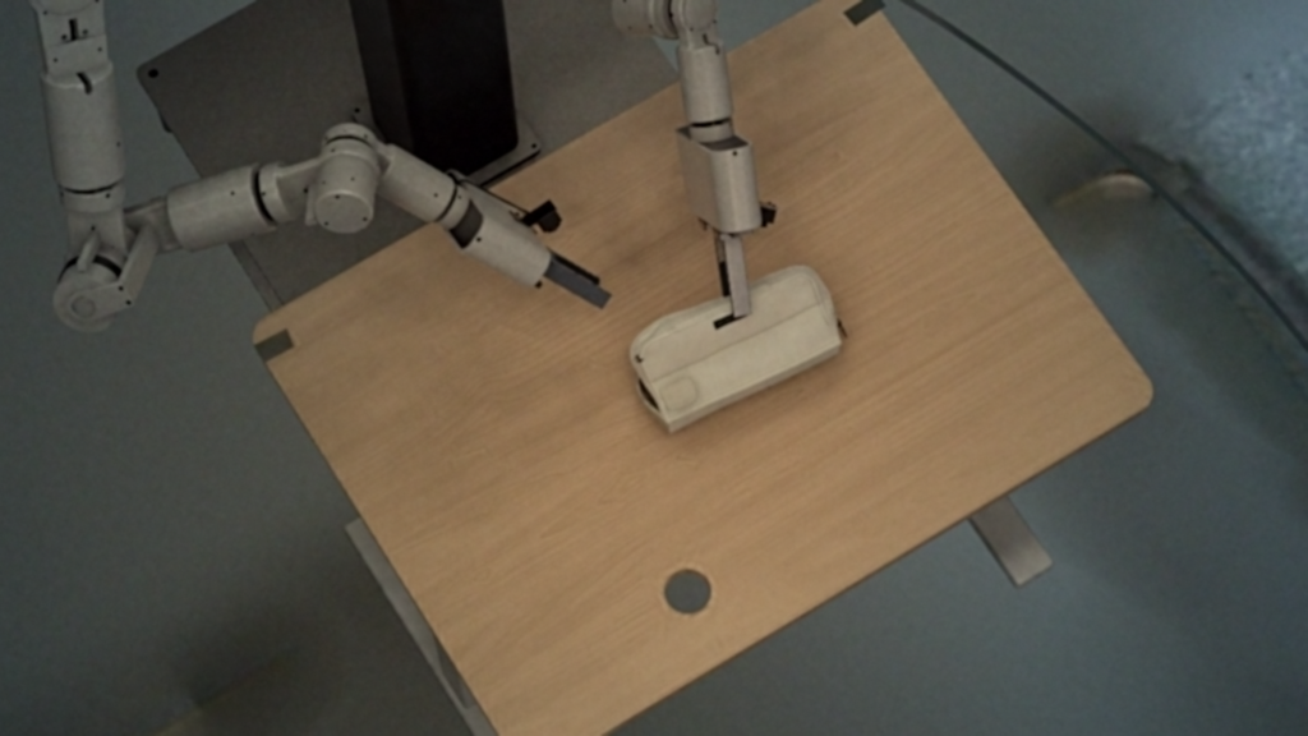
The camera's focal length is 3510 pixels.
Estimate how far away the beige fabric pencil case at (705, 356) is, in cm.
380.7
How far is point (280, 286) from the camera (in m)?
4.270
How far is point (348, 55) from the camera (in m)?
4.381
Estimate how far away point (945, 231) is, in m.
3.863
